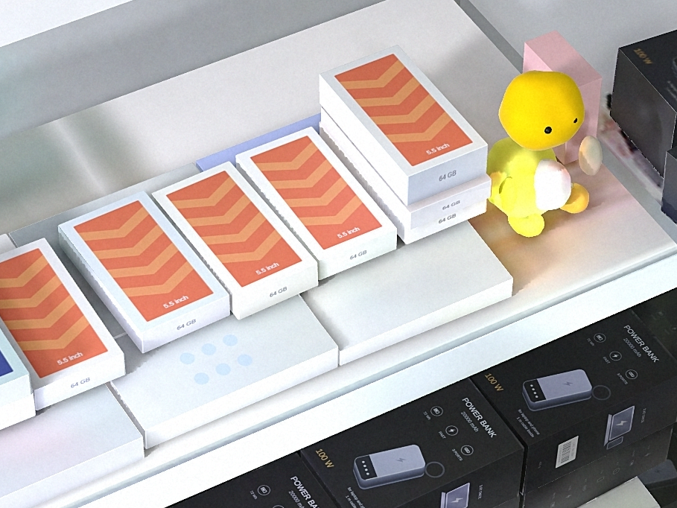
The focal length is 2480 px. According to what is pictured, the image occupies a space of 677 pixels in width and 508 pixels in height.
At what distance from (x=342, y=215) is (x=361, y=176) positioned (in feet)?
0.19

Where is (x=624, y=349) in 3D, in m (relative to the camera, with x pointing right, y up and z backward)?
(0.270, -0.090, -2.348)

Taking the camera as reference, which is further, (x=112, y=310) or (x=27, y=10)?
(x=112, y=310)

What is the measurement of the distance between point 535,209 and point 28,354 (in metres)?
0.46

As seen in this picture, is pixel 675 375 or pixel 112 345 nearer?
pixel 112 345

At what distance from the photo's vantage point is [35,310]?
203.6 centimetres

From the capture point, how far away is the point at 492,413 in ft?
7.51

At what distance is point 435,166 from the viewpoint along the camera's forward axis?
6.826 feet

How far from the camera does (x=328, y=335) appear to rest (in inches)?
80.94

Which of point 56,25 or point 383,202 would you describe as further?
point 383,202

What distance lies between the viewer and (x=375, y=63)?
217.1cm

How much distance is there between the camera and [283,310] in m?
2.08

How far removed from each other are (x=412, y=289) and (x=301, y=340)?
0.365 ft

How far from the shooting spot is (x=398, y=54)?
218.0cm

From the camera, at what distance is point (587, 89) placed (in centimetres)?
218.1

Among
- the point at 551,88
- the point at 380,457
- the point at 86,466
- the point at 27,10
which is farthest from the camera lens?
the point at 380,457

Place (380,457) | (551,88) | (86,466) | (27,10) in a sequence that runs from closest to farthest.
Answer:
(27,10) < (86,466) < (551,88) < (380,457)

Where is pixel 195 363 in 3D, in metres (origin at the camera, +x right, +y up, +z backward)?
(-0.117, -0.090, -2.033)

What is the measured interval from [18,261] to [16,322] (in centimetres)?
7.0

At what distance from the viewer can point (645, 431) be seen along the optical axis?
2365 mm

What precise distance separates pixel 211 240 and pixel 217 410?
160 millimetres

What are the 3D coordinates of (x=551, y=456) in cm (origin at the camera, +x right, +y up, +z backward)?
(19.7, -18.8, -230.2)

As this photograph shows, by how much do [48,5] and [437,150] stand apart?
1.501ft
